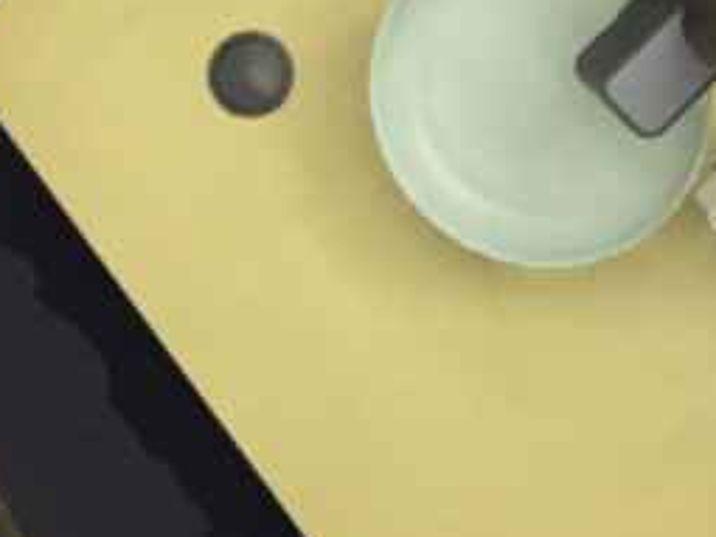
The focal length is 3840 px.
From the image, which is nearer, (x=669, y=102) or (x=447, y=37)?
(x=669, y=102)

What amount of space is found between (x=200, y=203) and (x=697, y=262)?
0.31m

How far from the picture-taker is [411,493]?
93.50 inches

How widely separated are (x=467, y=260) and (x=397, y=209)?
5.4cm

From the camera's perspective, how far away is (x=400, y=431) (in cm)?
237.8

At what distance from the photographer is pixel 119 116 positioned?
2.42m

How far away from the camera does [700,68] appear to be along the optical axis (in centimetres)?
204.5

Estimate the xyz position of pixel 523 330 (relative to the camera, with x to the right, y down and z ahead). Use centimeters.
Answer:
(10.2, 3.8, 237.0)

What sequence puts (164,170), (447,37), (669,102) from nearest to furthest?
(669,102)
(447,37)
(164,170)

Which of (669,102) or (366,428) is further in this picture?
(366,428)

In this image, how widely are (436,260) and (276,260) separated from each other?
0.330ft

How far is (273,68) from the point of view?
2402 millimetres

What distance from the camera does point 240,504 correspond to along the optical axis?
314.1 centimetres

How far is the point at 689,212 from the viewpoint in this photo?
235.9cm

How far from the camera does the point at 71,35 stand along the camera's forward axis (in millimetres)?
2423

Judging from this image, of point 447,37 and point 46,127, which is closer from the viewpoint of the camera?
point 447,37

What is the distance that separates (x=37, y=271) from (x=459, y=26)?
999mm

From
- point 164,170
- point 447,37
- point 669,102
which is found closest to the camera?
point 669,102

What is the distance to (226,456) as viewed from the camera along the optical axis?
123.81 inches

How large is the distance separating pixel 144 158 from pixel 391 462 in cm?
24.6

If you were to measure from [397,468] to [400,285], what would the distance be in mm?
113

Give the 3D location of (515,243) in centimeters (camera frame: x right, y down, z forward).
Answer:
(9.2, -1.5, 225.8)

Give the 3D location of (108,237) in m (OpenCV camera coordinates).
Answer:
(-0.157, -0.019, 2.412)
